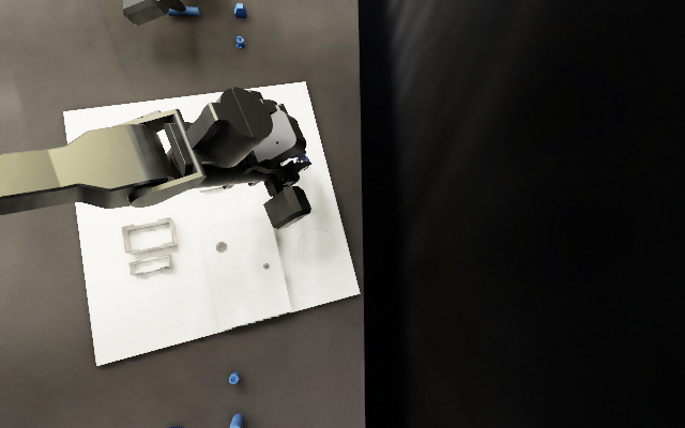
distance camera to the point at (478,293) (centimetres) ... 87.2
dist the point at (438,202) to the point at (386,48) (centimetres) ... 89.7
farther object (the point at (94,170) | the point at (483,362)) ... point at (483,362)
